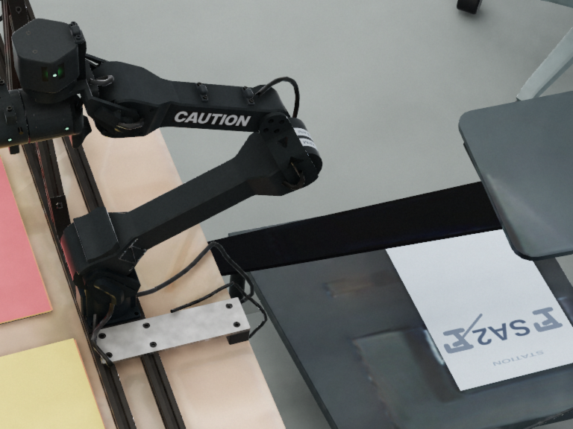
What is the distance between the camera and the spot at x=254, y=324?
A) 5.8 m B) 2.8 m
B)
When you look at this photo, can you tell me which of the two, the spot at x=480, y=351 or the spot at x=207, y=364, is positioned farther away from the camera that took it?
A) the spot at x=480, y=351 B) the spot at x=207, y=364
A)
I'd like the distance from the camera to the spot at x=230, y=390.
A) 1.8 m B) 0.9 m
A)
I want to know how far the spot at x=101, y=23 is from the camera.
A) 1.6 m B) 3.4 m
B)
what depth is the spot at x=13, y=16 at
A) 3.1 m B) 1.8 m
B)
